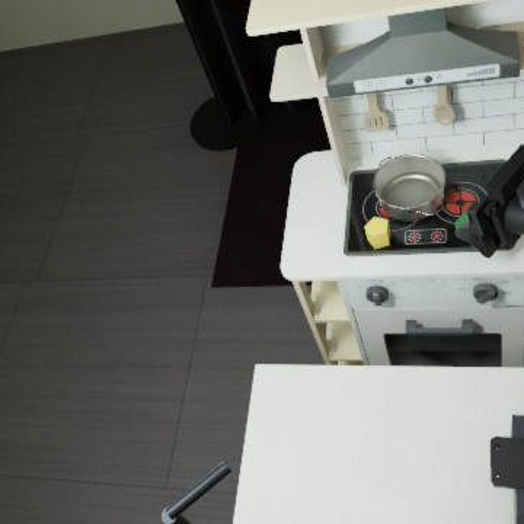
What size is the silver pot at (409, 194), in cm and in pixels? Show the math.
Actual span: about 12.7 cm
Opposite edges: (372, 187), (443, 187)
Span in the image = 443 - 372 = 71 px
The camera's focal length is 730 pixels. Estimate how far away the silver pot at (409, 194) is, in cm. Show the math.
Depth = focal length * actual span / span in the image = 730 * 12.7 / 71 = 130.6 cm
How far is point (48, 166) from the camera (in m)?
2.534
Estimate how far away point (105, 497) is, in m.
1.770
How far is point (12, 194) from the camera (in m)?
2.511
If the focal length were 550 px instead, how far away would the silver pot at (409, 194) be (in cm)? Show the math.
Depth = focal length * actual span / span in the image = 550 * 12.7 / 71 = 98.4 cm
